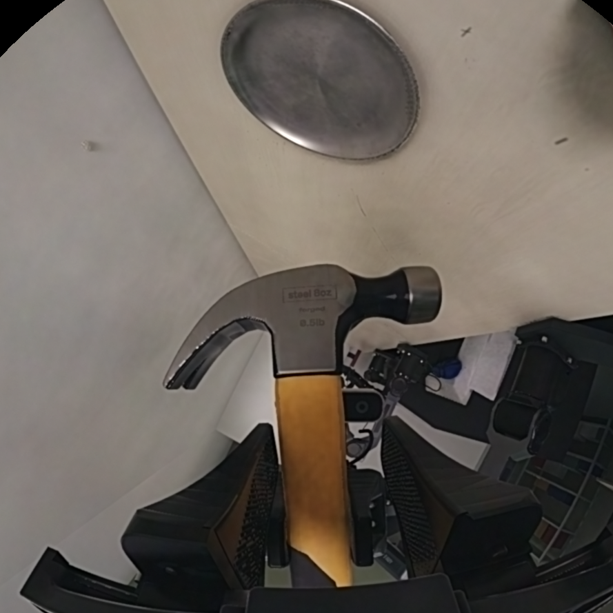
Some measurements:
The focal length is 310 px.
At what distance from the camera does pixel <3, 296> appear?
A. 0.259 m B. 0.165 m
A. 0.259 m
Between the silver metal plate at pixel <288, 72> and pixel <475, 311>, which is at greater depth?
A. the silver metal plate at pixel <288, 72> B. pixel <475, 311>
B. pixel <475, 311>
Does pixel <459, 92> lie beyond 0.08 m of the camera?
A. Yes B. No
A. Yes
